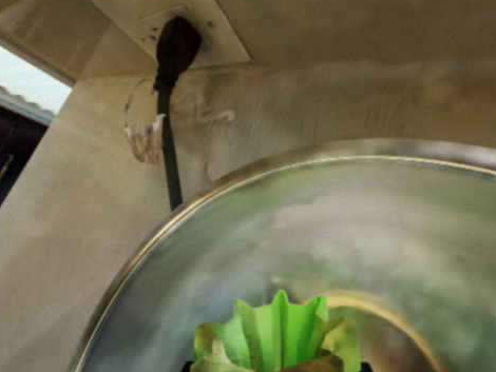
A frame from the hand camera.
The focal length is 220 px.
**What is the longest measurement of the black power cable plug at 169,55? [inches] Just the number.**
2.3

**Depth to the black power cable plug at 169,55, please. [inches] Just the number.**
6.5

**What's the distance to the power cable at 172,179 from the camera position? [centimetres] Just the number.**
15.4

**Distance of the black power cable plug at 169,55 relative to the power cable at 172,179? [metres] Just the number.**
0.097

